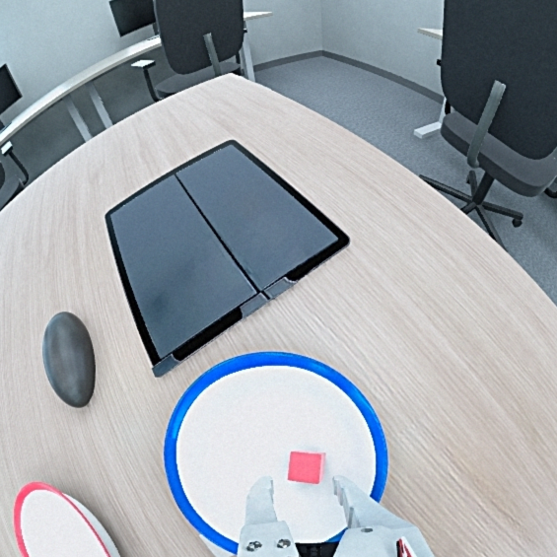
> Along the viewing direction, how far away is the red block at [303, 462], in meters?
I'd estimate 0.151m.
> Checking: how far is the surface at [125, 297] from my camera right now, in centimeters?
It's 26.4cm away.
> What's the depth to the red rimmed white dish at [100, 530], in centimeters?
Roughly 13.0cm from the viewpoint.
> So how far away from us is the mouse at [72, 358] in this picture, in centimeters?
20.6cm.
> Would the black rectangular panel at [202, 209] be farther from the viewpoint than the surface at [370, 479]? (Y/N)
Y
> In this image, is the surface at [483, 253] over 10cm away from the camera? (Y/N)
Y
